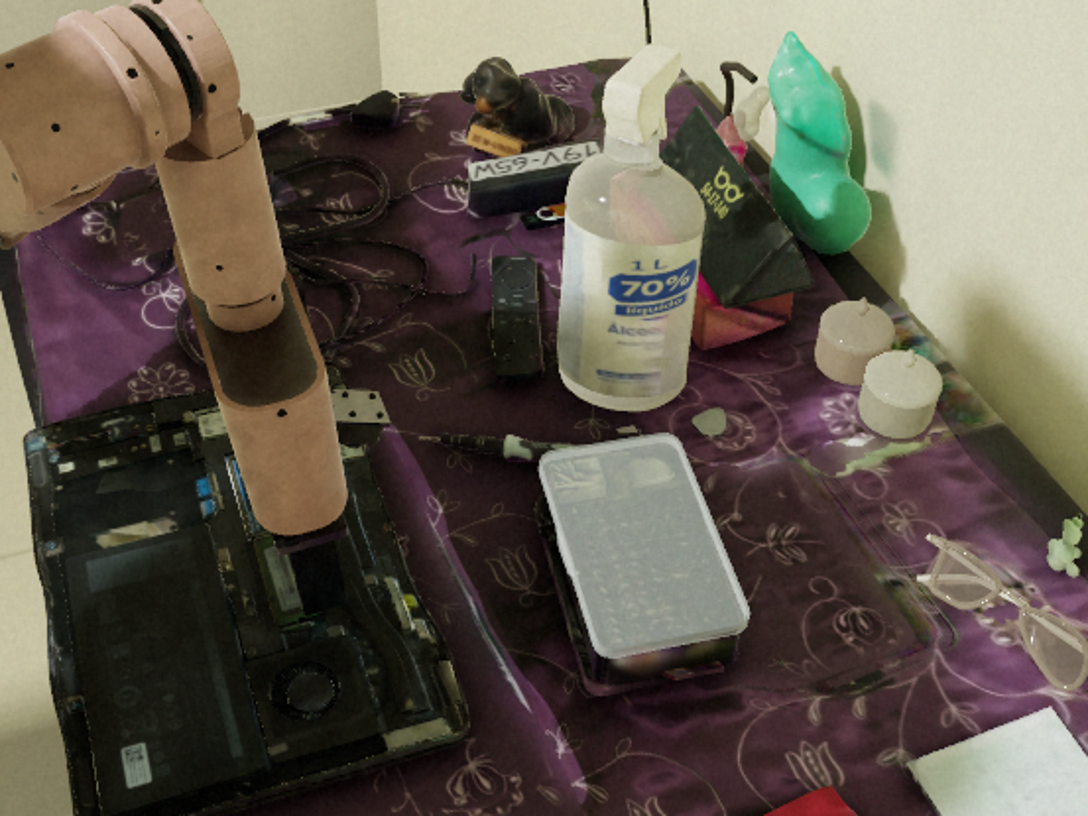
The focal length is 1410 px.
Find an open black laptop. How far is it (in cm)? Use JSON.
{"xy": [154, 673], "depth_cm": 80.3}
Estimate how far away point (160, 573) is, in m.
0.853
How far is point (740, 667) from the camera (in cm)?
84.9
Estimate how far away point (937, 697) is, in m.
0.842
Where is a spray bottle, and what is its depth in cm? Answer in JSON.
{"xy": [630, 354], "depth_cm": 95.7}
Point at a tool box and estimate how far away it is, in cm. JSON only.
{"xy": [665, 555], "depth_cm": 84.3}
